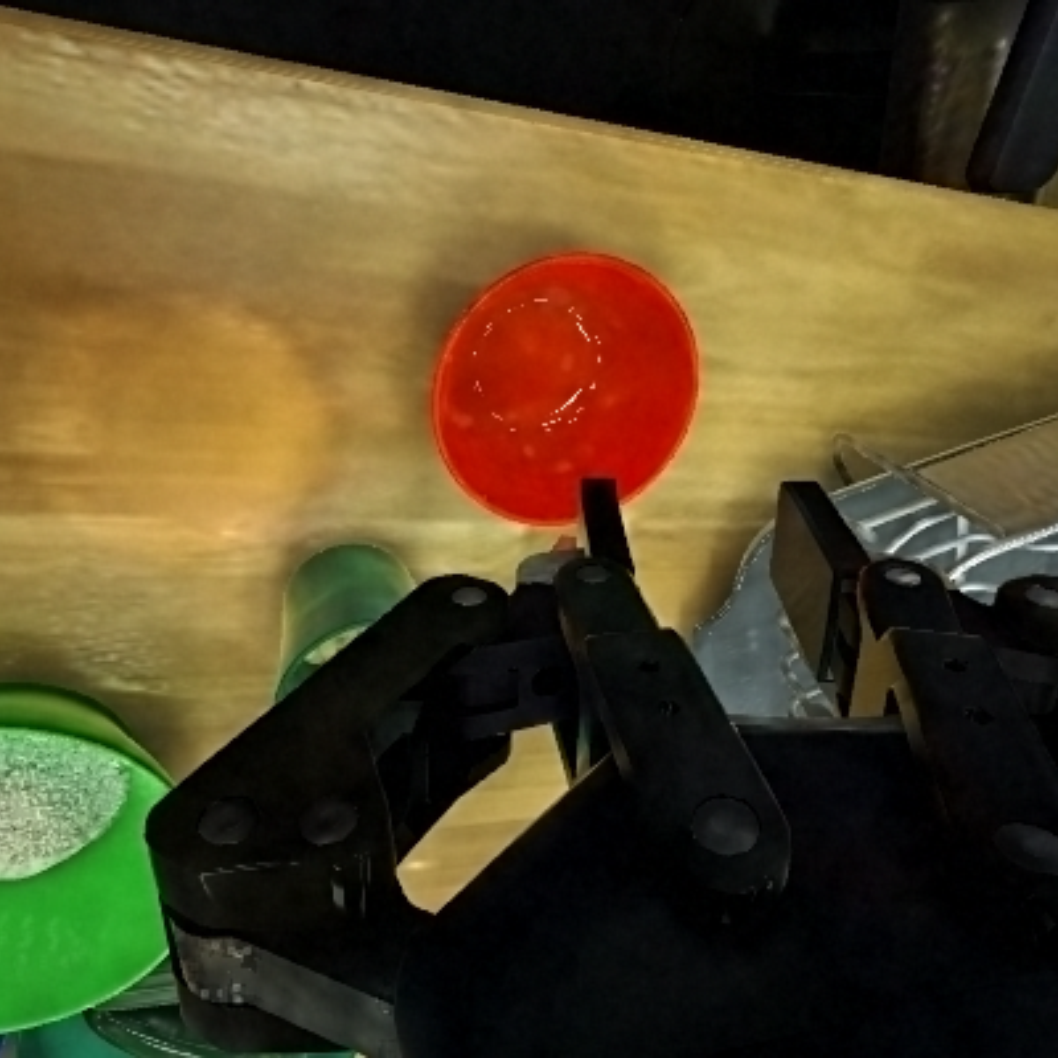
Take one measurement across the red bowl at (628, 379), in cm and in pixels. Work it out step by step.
Physical size: about 10.9 cm
Opposite edges: (564, 253), (564, 526)
Apparent size = 526 - 253 = 273 px
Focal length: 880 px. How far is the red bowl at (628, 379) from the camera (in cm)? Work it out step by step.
Distance = focal length * physical size / apparent size = 880 * 10.9 / 273 = 35.1 cm
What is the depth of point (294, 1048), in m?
0.090
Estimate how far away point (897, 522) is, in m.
0.459
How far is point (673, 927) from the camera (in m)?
0.073
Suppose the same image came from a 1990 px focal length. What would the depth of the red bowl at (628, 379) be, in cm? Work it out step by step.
Distance = focal length * physical size / apparent size = 1990 * 10.9 / 273 = 79.5 cm
